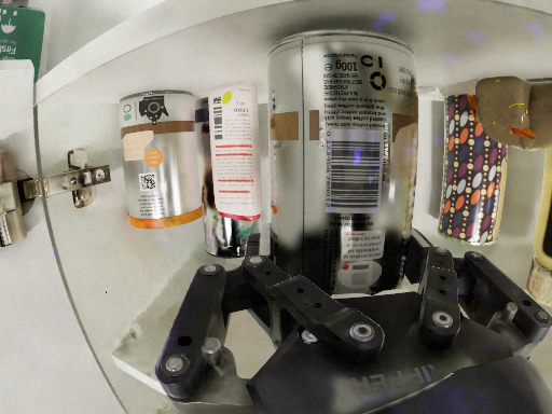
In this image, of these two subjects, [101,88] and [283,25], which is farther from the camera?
[101,88]

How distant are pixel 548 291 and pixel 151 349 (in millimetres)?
392

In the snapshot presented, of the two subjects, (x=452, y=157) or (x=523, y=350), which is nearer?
(x=523, y=350)

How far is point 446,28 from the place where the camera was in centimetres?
8.0

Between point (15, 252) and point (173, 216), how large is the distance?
0.139m

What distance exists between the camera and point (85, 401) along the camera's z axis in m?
0.182

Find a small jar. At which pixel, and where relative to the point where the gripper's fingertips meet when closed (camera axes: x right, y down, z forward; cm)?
(237, 168), offset (-6.5, -4.6, 6.4)

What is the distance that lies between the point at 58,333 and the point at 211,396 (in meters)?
0.211

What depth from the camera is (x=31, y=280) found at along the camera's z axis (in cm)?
15.3

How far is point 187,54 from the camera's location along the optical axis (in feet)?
0.400

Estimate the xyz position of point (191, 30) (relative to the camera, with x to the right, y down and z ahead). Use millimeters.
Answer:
(-34, -70, 92)

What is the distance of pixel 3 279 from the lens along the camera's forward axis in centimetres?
13.1

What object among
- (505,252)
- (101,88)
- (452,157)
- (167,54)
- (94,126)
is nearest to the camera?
(167,54)

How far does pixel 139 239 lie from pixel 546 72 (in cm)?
36.6

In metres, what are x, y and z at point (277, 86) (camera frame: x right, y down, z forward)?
(0.001, -0.049, 0.107)

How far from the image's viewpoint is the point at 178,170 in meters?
0.222

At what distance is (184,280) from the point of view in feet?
1.126

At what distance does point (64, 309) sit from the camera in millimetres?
179
